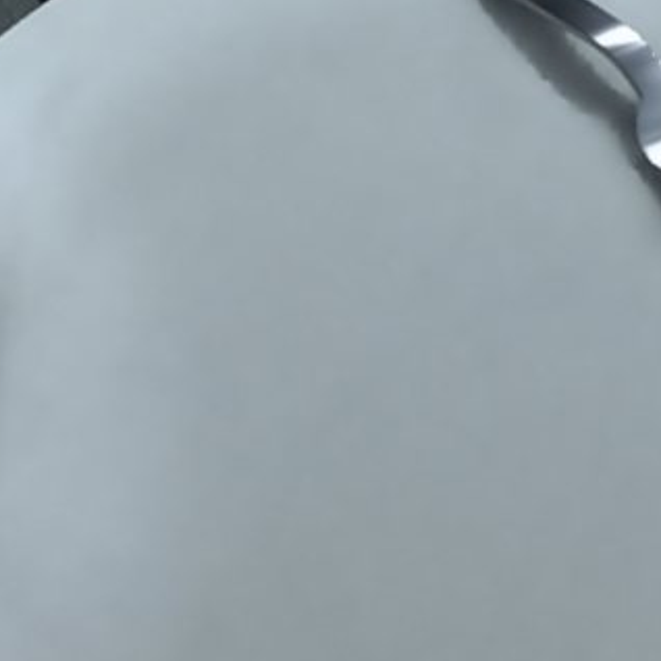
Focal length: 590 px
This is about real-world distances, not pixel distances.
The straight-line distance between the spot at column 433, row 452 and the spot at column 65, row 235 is 123 millimetres.
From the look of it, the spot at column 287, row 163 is 141 millimetres from the camera.
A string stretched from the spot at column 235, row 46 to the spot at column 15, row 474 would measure 156 millimetres.
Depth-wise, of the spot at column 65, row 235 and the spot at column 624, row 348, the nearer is the spot at column 624, row 348.
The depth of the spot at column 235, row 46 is 192 millimetres.
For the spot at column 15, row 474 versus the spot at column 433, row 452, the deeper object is the spot at column 15, row 474.
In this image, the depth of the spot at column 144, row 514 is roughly 100 millimetres.
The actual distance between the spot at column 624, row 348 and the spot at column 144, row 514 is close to 86 millimetres.
